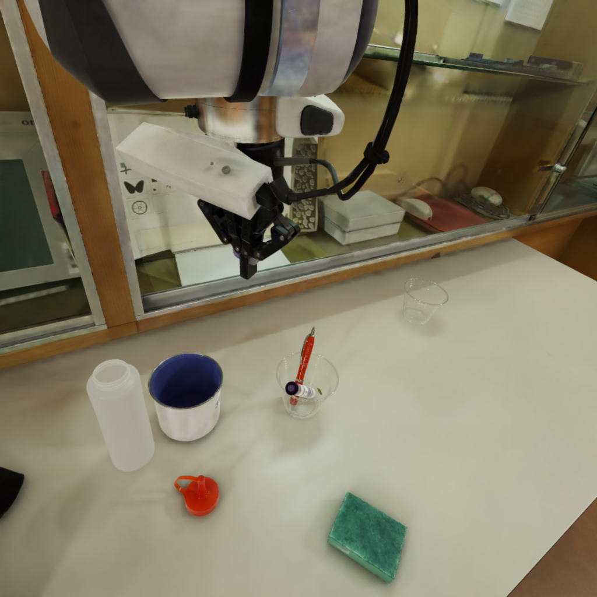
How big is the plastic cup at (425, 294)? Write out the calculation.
Physical span ~ 9.9 cm
Edge pixels: (424, 323), (427, 279)
Span in the image = sqrt((427 - 424)**2 + (323 - 279)**2) = 44 px
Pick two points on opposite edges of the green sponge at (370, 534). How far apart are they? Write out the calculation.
Physical span ~ 6.3 cm
Edge pixels: (355, 560), (385, 513)
Span in the image = sqrt((385 - 355)**2 + (560 - 513)**2) = 56 px
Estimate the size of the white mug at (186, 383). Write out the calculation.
Physical span ~ 12.1 cm
Edge pixels: (177, 354), (203, 436)
Span in the image = sqrt((203 - 177)**2 + (436 - 354)**2) = 86 px
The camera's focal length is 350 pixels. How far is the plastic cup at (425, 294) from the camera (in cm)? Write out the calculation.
Distance = focal length * physical span / span in the image = 350 * 9.9 / 44 = 78.8 cm
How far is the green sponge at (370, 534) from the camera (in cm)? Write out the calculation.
Distance = focal length * physical span / span in the image = 350 * 6.3 / 56 = 39.4 cm
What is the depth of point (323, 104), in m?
0.309
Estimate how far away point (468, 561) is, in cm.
43.0
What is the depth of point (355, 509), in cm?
44.1
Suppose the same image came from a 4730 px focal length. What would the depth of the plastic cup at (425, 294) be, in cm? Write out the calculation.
Distance = focal length * physical span / span in the image = 4730 * 9.9 / 44 = 1064.2 cm
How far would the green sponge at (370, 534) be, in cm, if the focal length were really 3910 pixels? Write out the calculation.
Distance = focal length * physical span / span in the image = 3910 * 6.3 / 56 = 439.9 cm
